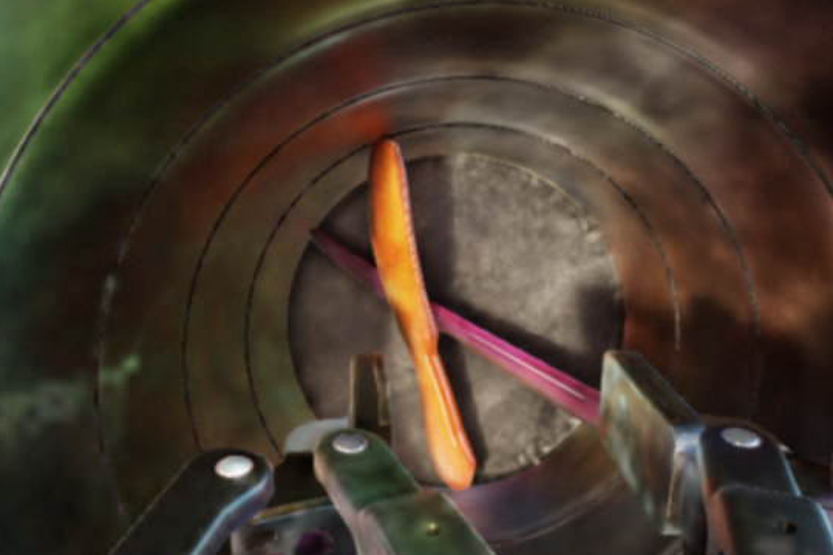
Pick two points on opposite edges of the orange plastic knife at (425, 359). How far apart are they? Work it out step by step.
Physical size: about 17.2 cm
Edges: (373, 145), (457, 489)
Apparent size = sqrt((457 - 373)^2 + (489 - 145)^2) = 354 px
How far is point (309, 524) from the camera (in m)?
0.113
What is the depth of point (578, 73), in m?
0.238
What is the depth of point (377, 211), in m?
0.326
